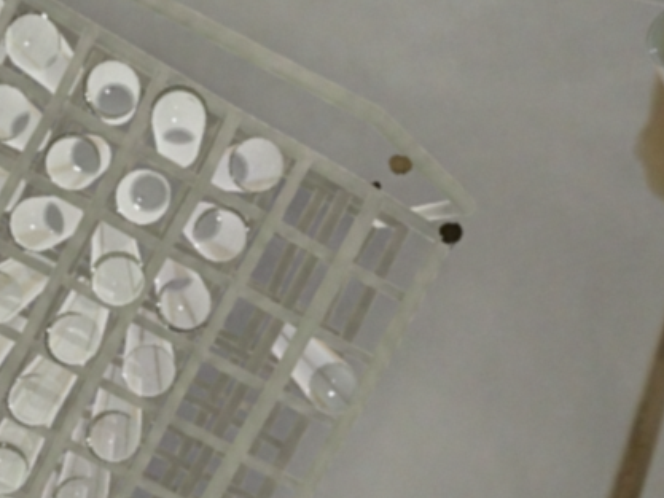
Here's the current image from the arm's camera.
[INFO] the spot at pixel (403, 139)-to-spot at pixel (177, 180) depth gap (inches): 2.3
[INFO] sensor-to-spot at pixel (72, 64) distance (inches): 7.7
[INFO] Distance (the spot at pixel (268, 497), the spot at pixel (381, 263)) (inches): 2.6
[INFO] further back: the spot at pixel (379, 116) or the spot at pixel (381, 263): spot at pixel (381, 263)
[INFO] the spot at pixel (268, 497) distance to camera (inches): 9.5
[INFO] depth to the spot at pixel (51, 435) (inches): 7.9
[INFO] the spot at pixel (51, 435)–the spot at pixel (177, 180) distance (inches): 3.6
